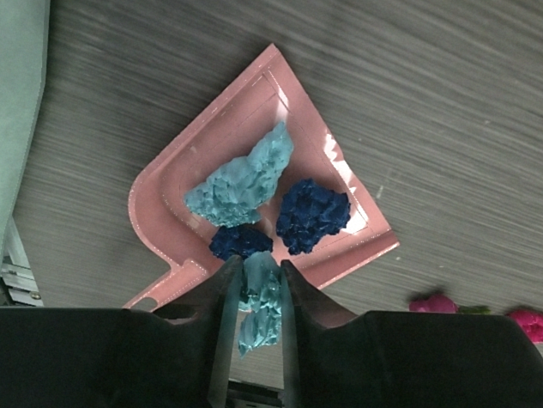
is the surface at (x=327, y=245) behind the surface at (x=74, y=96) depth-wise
Yes

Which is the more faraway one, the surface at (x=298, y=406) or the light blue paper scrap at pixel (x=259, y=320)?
The light blue paper scrap at pixel (x=259, y=320)

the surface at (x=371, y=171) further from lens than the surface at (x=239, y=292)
Yes

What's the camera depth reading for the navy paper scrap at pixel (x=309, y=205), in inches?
Approx. 6.0 inches

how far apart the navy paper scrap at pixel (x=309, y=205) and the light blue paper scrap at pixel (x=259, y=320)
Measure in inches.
Approx. 2.9 inches

